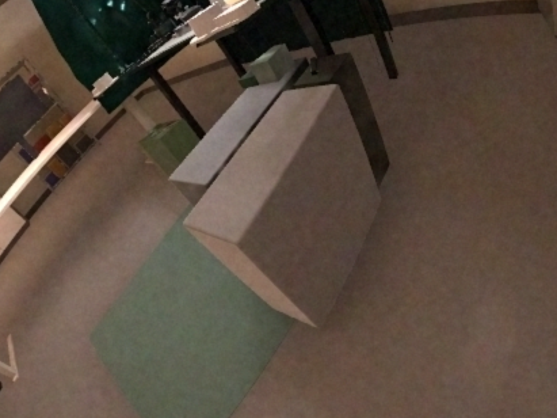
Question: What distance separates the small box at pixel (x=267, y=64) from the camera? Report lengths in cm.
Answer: 91.7

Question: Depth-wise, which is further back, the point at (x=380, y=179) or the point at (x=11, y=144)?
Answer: point at (x=11, y=144)

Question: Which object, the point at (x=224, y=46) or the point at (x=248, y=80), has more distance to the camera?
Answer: point at (x=224, y=46)

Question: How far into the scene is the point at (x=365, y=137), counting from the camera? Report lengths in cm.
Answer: 99.7

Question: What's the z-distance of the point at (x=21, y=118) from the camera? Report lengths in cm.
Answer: 152.9

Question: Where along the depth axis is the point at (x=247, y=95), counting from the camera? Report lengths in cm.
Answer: 100.8

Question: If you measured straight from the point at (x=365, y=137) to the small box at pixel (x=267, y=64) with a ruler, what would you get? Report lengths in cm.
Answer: 40.7

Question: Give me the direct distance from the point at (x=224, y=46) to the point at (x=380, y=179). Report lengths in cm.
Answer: 152.0

